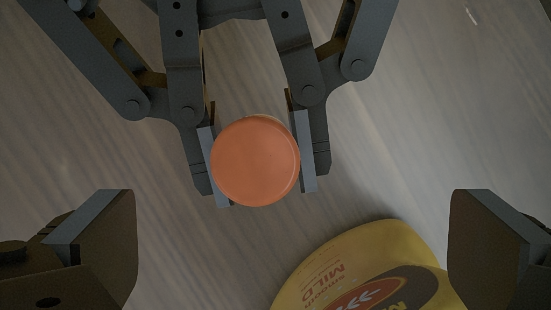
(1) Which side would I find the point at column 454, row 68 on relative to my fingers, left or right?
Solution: right
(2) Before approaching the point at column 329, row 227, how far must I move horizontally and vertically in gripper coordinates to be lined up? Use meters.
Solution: right: 0.026 meters / down: 0.063 meters
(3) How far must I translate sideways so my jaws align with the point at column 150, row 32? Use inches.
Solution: left: 2.8 inches
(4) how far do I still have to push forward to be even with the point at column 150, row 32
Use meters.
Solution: about 0.200 meters
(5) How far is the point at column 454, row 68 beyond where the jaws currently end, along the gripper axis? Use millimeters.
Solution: about 197 millimeters
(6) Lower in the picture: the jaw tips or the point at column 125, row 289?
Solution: the point at column 125, row 289
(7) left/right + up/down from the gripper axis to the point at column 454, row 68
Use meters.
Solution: right: 0.092 meters / up: 0.023 meters
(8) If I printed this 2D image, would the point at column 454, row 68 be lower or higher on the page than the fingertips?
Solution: higher
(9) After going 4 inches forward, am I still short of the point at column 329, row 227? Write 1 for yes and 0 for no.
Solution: 1
